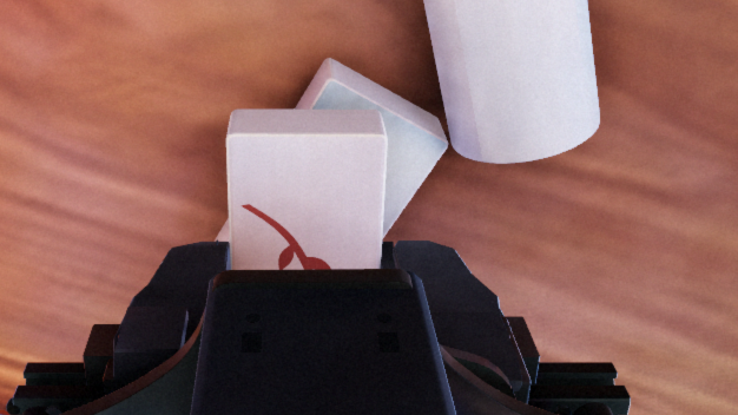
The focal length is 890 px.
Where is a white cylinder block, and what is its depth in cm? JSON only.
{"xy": [516, 109], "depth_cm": 16.5}
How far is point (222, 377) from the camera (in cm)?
9.8
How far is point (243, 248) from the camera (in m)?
0.17
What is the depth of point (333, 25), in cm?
18.7
